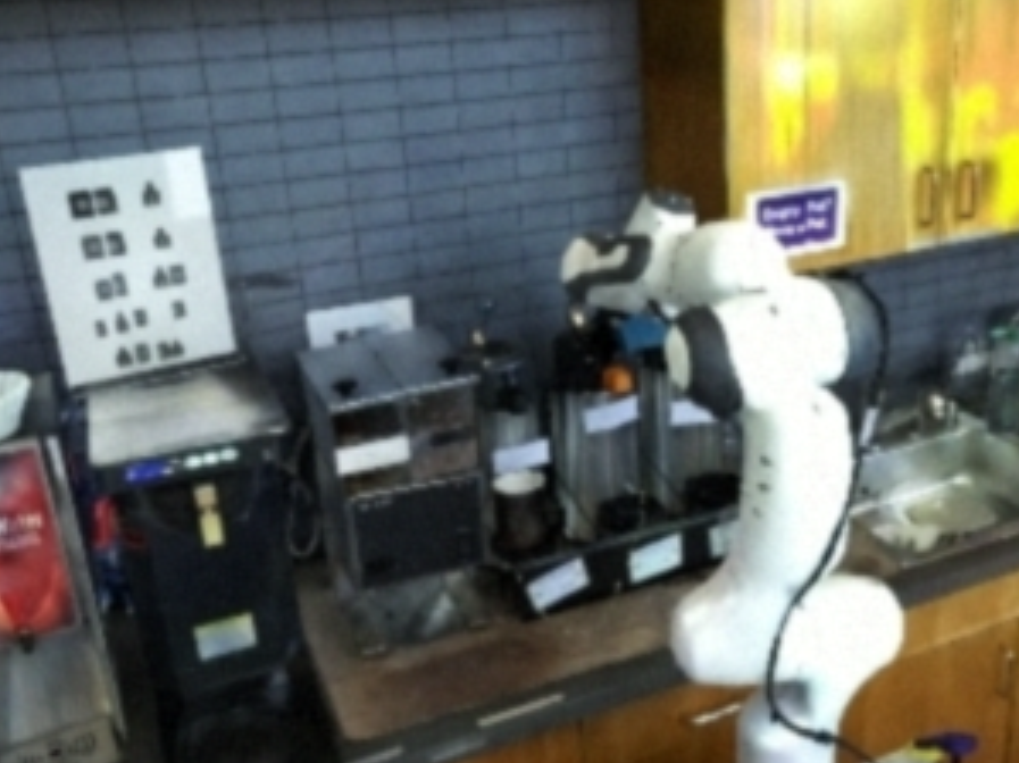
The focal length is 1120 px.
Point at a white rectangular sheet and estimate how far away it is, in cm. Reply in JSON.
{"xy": [97, 270], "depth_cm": 144.9}
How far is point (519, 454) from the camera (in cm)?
183.9
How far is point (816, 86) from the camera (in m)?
1.82
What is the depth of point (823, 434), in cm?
106.6
